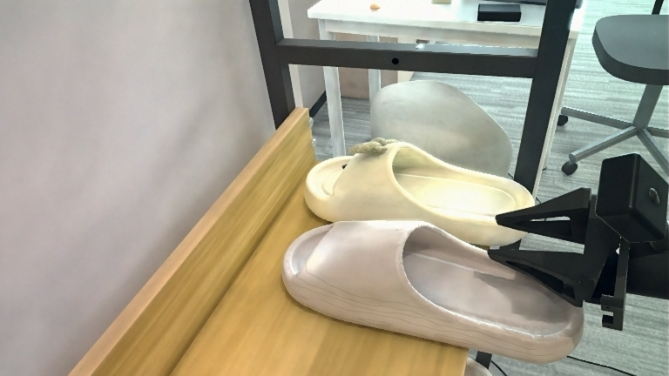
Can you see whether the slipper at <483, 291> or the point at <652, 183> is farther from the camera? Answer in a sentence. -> It would be the slipper at <483, 291>.
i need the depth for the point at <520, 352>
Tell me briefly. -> Close to 37.8 cm.
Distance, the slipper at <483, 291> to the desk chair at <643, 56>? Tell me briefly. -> Looks like 155.3 cm.
